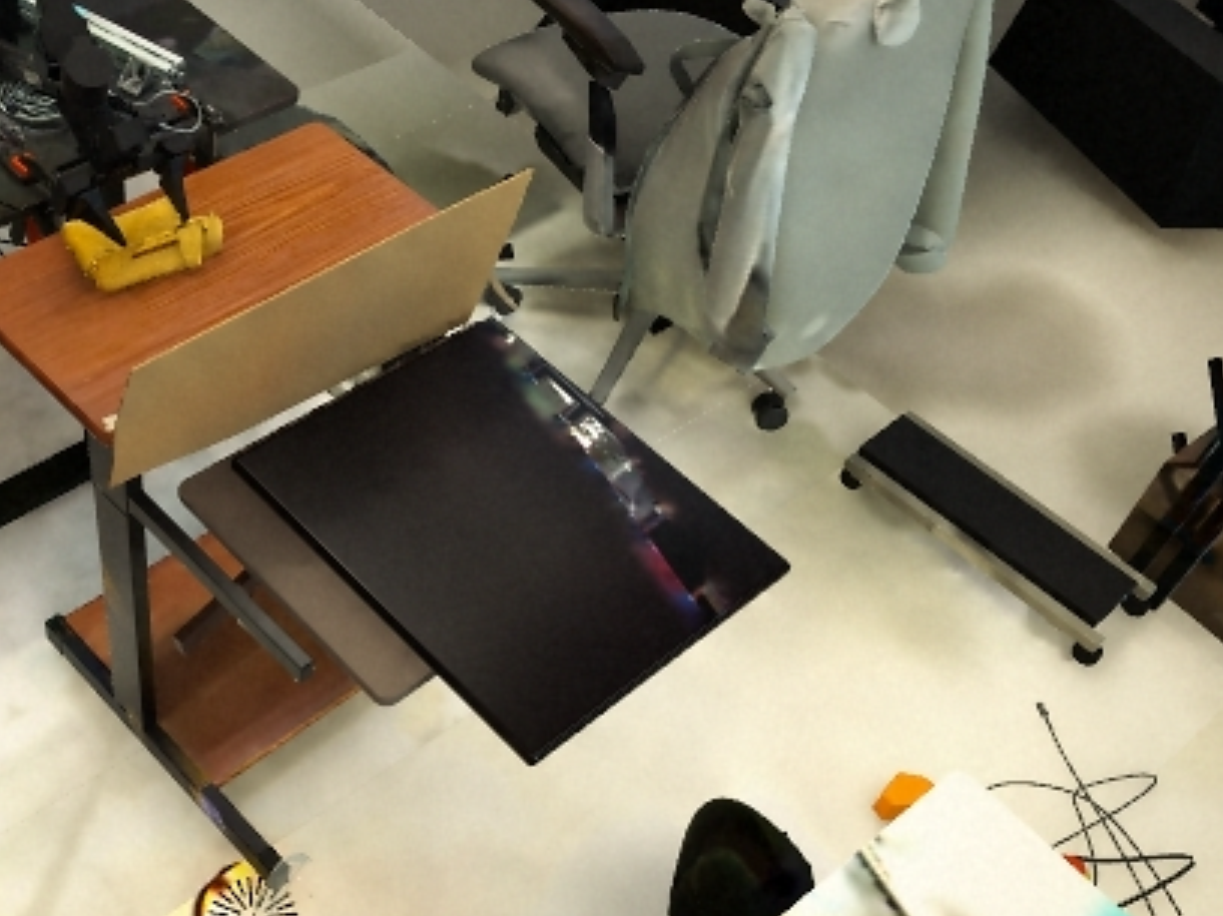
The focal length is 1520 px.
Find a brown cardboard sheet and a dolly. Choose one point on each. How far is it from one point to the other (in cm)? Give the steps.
Brown cardboard sheet: at (401, 268), depth: about 182.7 cm
Dolly: at (975, 518), depth: about 267.5 cm
Gap across the image: about 105.9 cm
Depth gap = 267.5 - 182.7 = 84.8 cm
Distance = sqrt(gap across the image^2 + depth gap^2) = sqrt(105.9^2 + 84.8^2) = 135.7 cm
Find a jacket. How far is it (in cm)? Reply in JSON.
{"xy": [806, 241], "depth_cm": 234.6}
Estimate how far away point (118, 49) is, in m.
2.205
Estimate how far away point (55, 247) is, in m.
1.917
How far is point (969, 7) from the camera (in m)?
2.275
